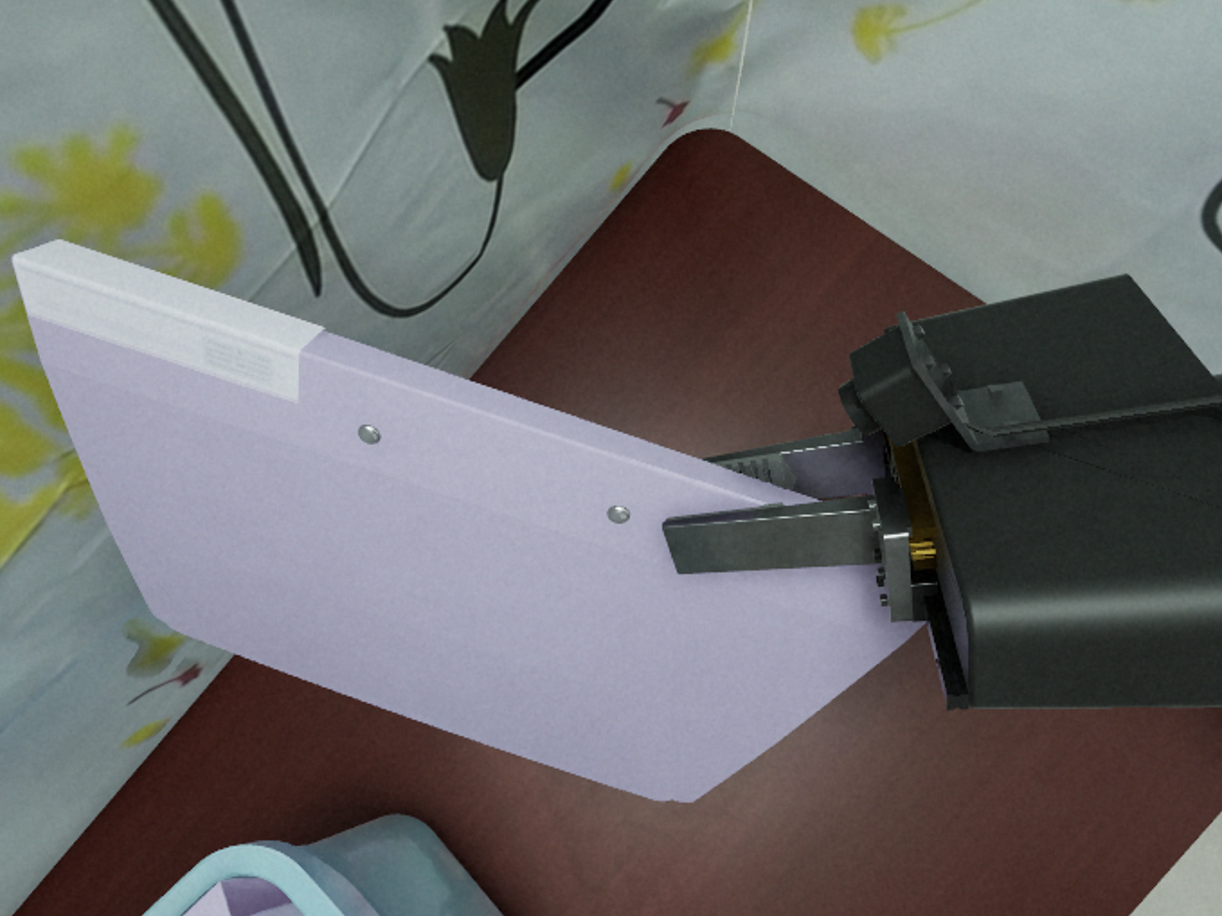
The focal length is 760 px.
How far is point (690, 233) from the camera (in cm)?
63.3
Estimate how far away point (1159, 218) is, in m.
0.403
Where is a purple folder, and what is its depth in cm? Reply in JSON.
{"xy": [182, 425], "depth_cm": 27.0}
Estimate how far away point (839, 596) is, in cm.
26.3
